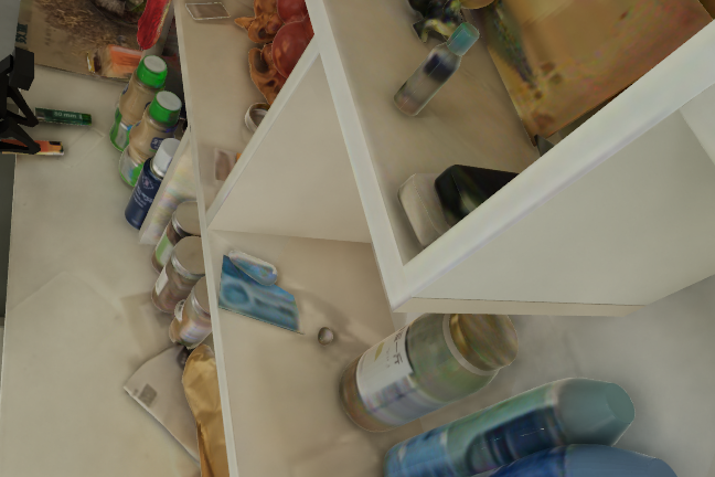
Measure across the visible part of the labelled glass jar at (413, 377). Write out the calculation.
Actual size ≈ 6.9 cm
Edge pixels: (387, 338), (434, 410)
Apparent size = √((434 - 387)² + (410 - 338)²) = 86 px
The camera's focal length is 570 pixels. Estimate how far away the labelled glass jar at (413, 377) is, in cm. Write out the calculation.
Depth = focal length · actual size / apparent size = 570 · 6.9 / 86 = 45.7 cm
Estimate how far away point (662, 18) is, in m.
0.36
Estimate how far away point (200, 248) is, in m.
0.71
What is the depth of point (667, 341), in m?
0.37
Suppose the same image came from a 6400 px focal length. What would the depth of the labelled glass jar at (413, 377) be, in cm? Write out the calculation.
Depth = focal length · actual size / apparent size = 6400 · 6.9 / 86 = 513.5 cm
